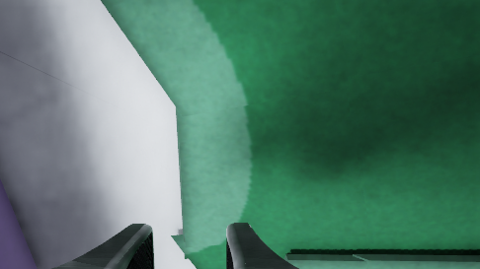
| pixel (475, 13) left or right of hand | Right. |
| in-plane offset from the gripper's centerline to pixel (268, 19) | Right: 0.9 inches / up: 2.8 inches. |
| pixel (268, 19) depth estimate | 5.9 inches. |
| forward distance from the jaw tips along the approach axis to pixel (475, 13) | 0.2 inches. |
